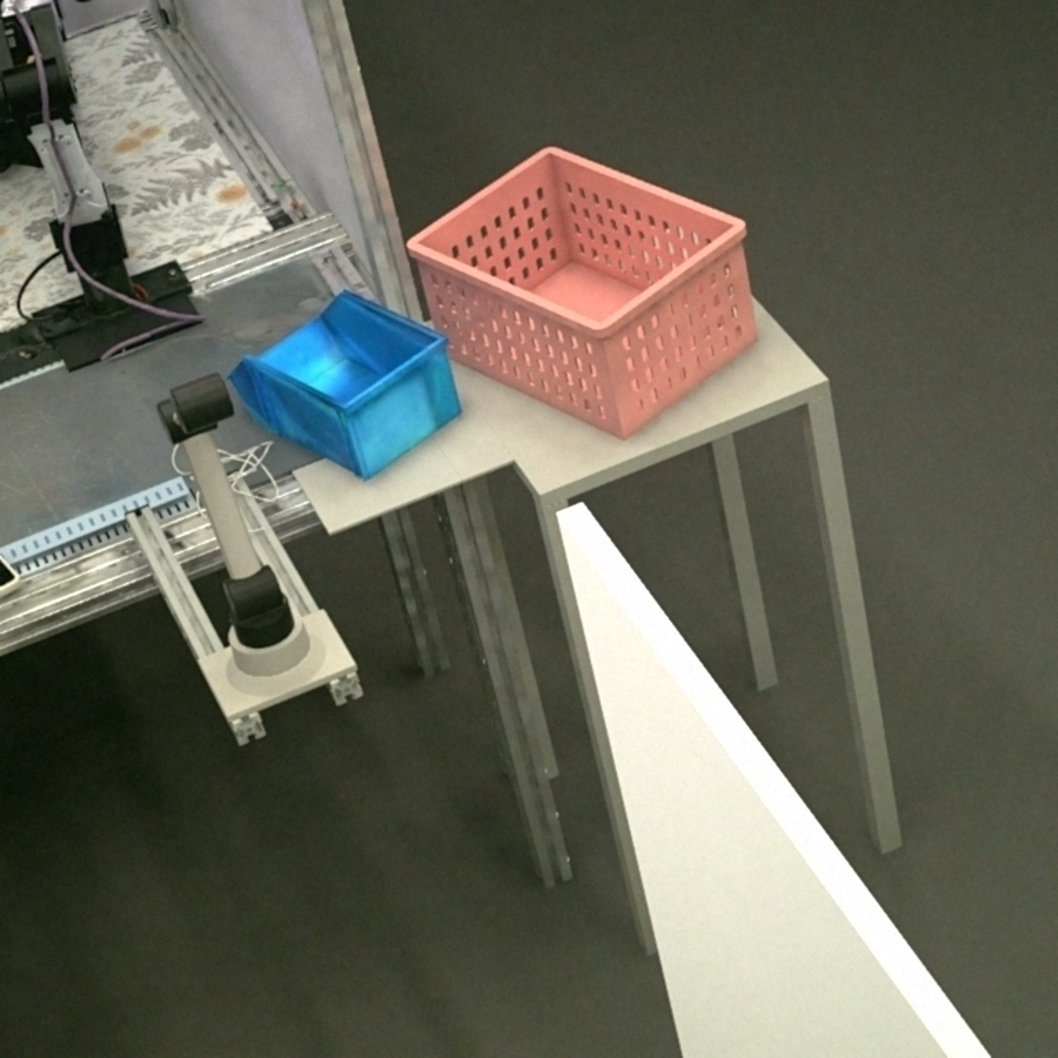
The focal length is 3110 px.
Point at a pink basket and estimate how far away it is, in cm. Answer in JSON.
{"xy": [601, 332], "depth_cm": 348.3}
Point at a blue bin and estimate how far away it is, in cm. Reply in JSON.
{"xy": [372, 382], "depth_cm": 377.1}
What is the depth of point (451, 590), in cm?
466.5
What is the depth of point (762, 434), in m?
4.820
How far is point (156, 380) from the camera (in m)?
3.868
